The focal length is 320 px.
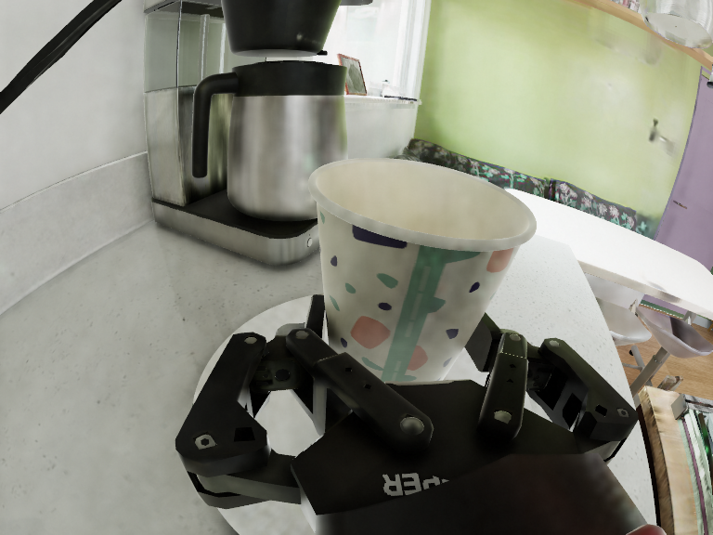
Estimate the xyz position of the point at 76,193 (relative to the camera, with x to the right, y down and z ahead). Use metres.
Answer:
(-0.340, -0.090, 0.273)

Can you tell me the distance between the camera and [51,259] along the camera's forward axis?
0.257 m

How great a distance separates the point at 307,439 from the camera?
17.2 cm

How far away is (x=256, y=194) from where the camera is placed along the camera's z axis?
1.037ft

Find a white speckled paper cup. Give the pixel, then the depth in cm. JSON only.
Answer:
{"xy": [387, 247], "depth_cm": 8.8}

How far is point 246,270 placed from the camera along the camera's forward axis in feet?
1.061

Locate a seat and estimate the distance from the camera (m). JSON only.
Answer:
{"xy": [674, 340], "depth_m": 0.771}

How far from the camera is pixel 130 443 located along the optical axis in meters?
0.144

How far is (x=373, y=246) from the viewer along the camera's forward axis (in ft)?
0.295

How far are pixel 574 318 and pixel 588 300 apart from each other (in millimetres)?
63

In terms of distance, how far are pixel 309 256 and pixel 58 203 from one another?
0.323m

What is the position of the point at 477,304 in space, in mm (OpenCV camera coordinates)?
(41, 13, 103)

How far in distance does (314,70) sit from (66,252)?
0.362m

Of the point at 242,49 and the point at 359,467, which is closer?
the point at 359,467

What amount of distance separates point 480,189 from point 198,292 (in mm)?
264

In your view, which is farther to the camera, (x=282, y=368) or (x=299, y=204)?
(x=299, y=204)

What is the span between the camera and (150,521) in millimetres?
107

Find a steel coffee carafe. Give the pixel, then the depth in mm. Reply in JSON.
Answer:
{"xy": [266, 115], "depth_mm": 279}

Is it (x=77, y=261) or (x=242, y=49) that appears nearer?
(x=242, y=49)

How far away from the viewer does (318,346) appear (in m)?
0.107
